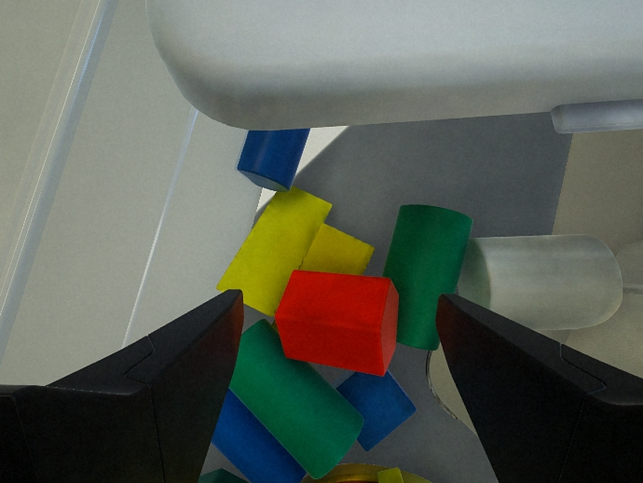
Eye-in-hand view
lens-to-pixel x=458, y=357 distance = 9.5 cm
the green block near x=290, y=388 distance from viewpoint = 14.9 cm
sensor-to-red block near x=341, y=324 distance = 13.3 cm
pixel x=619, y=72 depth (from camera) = 5.5 cm
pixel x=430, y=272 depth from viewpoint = 15.9 cm
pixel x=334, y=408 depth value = 15.1 cm
